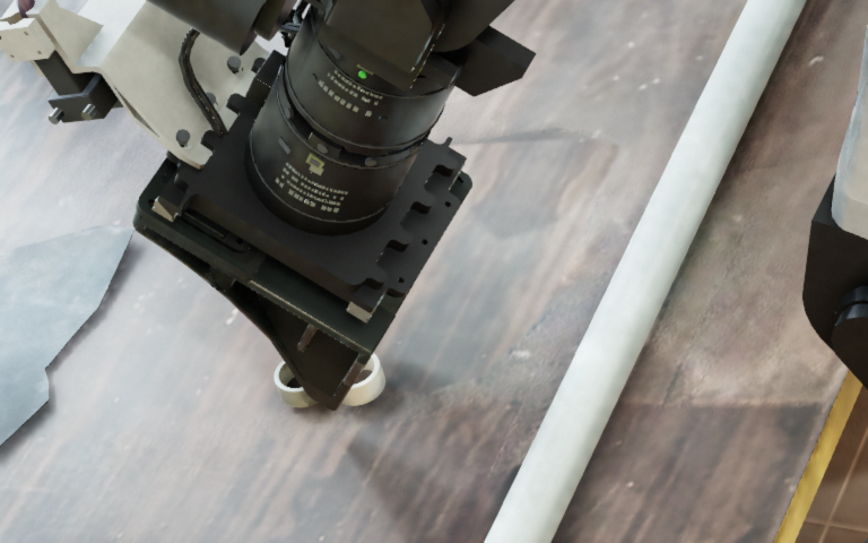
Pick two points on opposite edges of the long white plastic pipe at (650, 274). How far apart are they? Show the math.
Actual size ≈ 2.1 cm
Edges: (621, 260), (671, 284)
Size in pixels = √((671 − 621)² + (284 − 260)²) = 55 px
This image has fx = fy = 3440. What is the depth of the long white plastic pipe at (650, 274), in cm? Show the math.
Depth = focal length × actual size ÷ size in pixels = 3440 × 2.1 ÷ 55 = 131.3 cm
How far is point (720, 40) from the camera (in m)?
1.429
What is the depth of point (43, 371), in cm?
137.7
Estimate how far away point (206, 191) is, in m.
1.226
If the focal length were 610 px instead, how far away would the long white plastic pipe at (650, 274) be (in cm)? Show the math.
Depth = focal length × actual size ÷ size in pixels = 610 × 2.1 ÷ 55 = 23.3 cm
